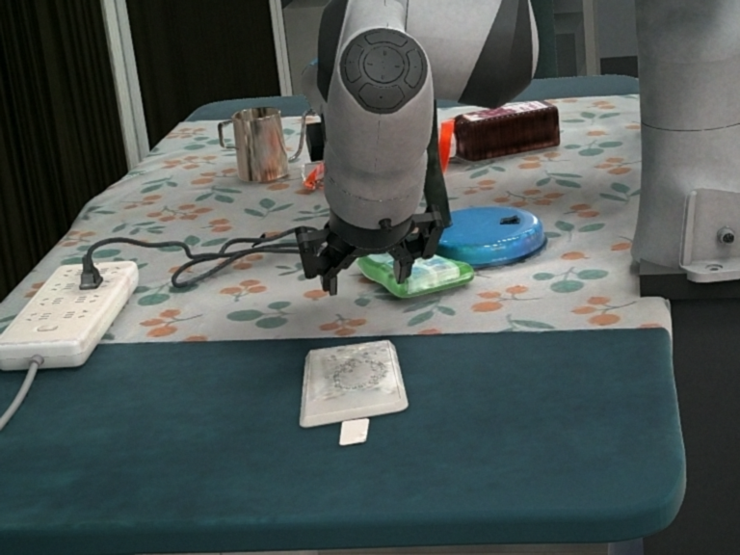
how far away is the white rectangular slab at (378,389) from the camera in this shot
1.33 m.
Work out how far point (208,288) is from the camera's viewpoint.
1.65 m.
Determine whether the white power strip at (73,332) or point (57,187) is closer to the camera.
The white power strip at (73,332).
In terms of distance from the camera, does the silver metal pitcher at (260,145) exceed the black power cord at (243,252)?
Yes.
The grape juice bottle at (512,135) and point (209,495): which is further from the camera?
The grape juice bottle at (512,135).
Which is at less depth: point (383,54) or point (172,251)?
Point (383,54).
